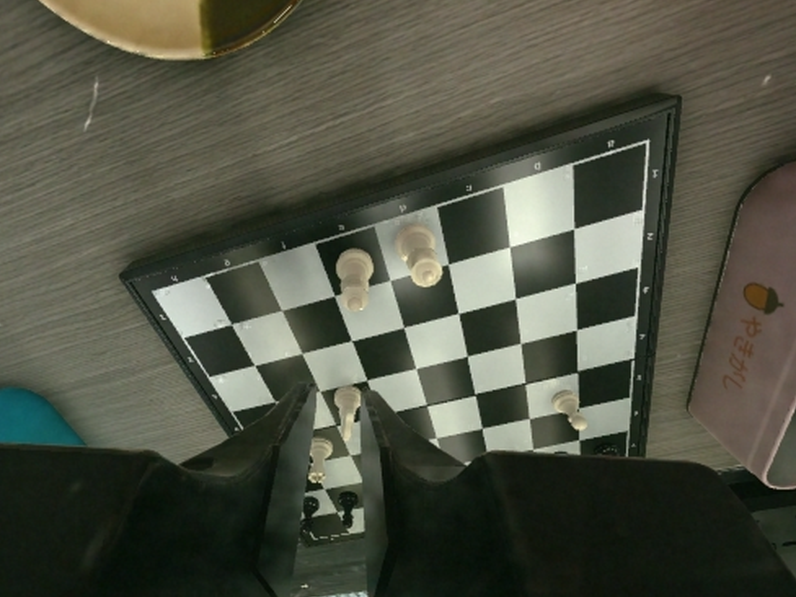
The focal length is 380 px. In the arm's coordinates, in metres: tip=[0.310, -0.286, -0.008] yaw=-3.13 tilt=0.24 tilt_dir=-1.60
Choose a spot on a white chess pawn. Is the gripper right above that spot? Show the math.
White chess pawn: pixel (566, 403)
Where the gripper would land: (343, 287)
Offset right in the image: about 0.142 m
Offset up in the image: about -0.072 m
Image right, in the arm's axes = (cos(yaw), sin(yaw)) = (cos(-3.13), sin(-3.13)) = (-1.000, -0.012)
Image up, in the arm's axes = (-sin(yaw), cos(yaw)) = (0.012, -1.000)
Move = offset right * image right + offset up * image up = 0.142 * (-1.000, -0.012) + (-0.072) * (0.012, -1.000) = (-0.143, 0.070) m
Target = tip + move = (0.310, -0.286) + (-0.143, 0.070) = (0.167, -0.216) m
Length of the move = sqrt((-0.143)^2 + 0.070^2) = 0.159 m
Lined up (within 0.02 m)? 0.159 >= 0.02, so no
